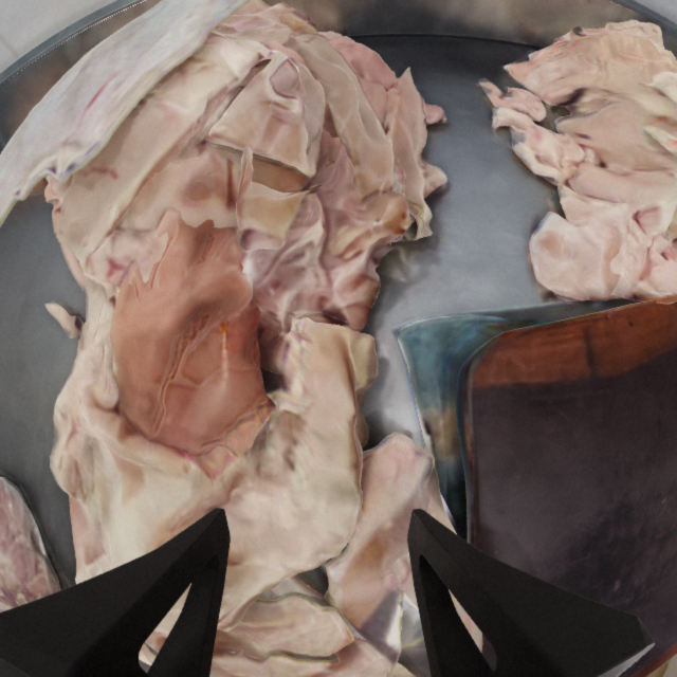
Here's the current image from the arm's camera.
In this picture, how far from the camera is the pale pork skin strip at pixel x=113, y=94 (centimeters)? 11.5 cm
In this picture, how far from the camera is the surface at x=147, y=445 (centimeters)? 18.1 cm
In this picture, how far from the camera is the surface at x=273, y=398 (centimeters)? 20.6 cm
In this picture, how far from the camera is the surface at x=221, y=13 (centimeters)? 11.6 cm
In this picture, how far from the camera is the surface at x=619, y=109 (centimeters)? 18.5 cm
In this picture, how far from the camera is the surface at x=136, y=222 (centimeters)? 16.2 cm
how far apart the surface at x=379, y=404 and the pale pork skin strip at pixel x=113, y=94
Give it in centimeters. 23.2 cm
